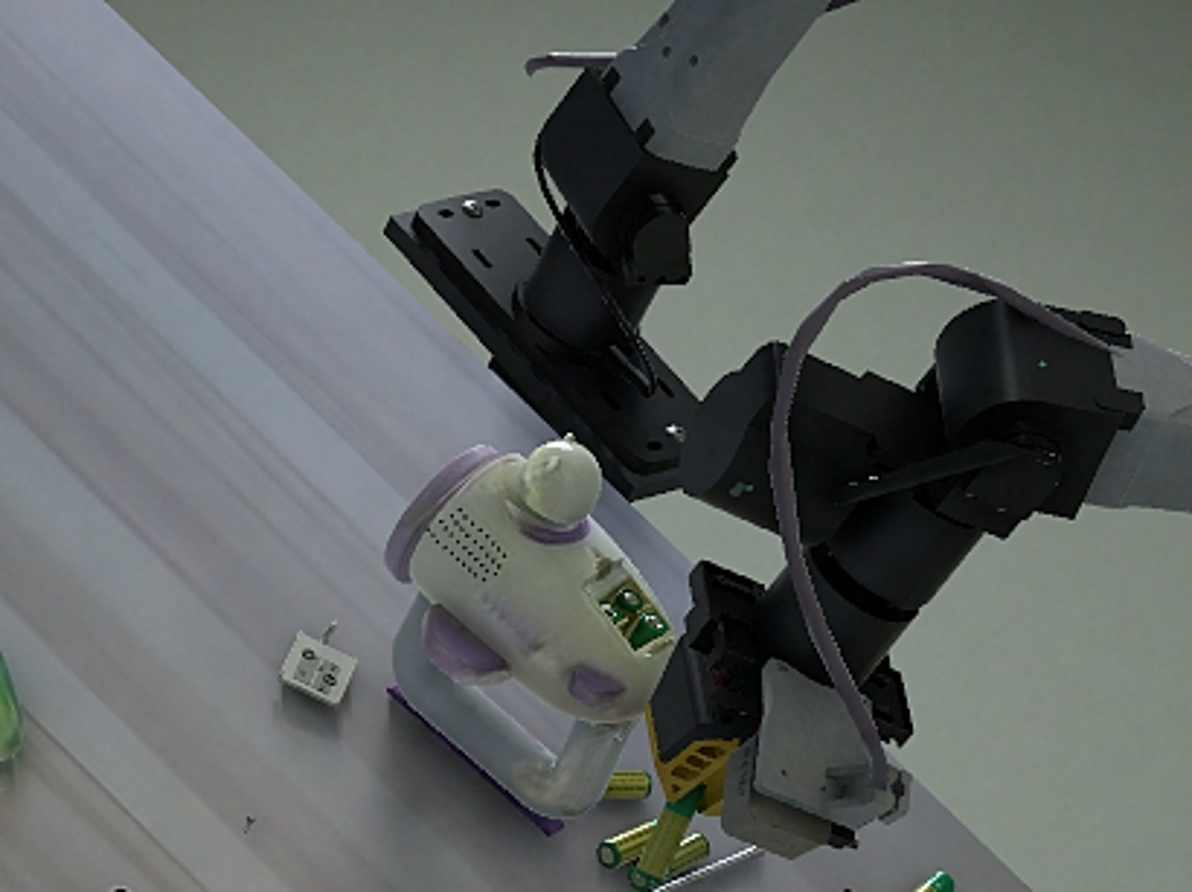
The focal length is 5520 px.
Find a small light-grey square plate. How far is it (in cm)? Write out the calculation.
Location: (321, 669)
Edges: (293, 644), (351, 673)
Apparent span = √((351 - 293)² + (673 - 644)²) = 65 px
Actual span ≈ 3.0 cm
Depth = focal length × actual span / apparent span = 5520 × 3.0 / 65 = 254.8 cm
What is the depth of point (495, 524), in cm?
251.2
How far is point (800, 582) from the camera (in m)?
2.219
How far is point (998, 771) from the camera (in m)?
4.006
